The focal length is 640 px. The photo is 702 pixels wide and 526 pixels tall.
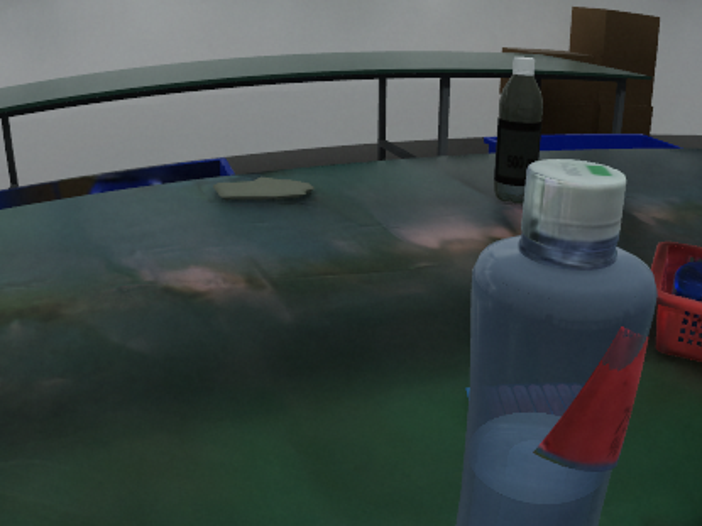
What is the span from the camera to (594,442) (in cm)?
19.6

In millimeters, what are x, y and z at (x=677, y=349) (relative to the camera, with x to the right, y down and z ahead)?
(287, 73, 514)

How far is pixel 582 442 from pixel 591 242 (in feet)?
0.216

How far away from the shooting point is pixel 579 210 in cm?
18.1

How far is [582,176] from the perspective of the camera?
0.184 m

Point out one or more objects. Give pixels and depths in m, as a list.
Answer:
- translucent bottle (533, 487): 0.205 m
- red plastic basket (669, 313): 0.504 m

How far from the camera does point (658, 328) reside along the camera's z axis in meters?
0.518

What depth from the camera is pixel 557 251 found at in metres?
0.188

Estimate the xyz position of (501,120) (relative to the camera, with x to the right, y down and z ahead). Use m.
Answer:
(0.213, -0.207, 0.896)

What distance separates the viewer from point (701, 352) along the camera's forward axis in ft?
1.649

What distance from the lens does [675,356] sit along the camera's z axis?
1.702 ft

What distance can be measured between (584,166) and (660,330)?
386 millimetres

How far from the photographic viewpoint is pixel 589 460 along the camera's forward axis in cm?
19.9
